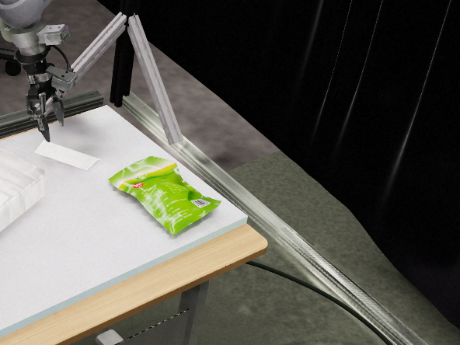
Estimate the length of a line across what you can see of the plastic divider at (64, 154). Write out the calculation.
Actual span: about 13.1 cm
Edge pixels: (38, 146), (92, 164)
Span in pixels = sqrt((92 - 38)^2 + (164 - 146)^2) = 57 px
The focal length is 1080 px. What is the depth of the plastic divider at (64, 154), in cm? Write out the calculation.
Distance = focal length * actual span / span in pixels = 1080 * 13.1 / 57 = 248.2 cm
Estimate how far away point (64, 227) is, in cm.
219.5
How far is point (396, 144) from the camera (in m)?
3.245
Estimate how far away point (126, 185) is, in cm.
228.8
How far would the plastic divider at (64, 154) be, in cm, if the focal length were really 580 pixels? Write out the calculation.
Distance = focal length * actual span / span in pixels = 580 * 13.1 / 57 = 133.3 cm
